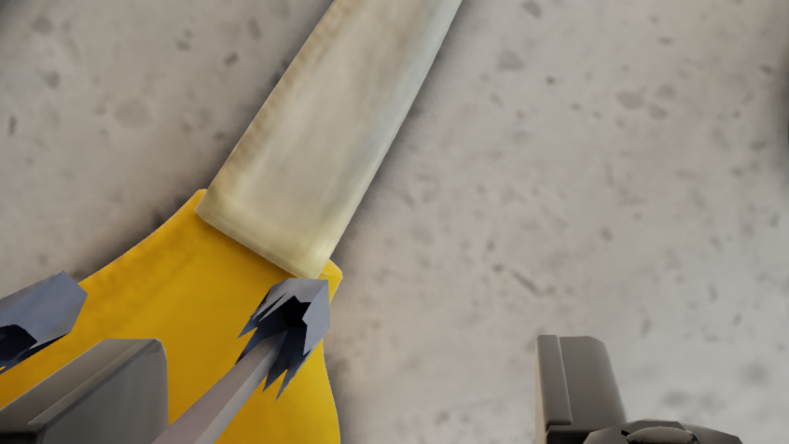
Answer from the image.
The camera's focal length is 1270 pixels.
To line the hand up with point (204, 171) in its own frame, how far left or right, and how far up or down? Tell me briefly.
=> Go 3.7 cm left and 2.0 cm up.
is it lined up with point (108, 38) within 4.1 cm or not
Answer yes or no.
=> no
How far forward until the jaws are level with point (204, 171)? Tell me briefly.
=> Roughly 8.8 cm ahead of the tips.
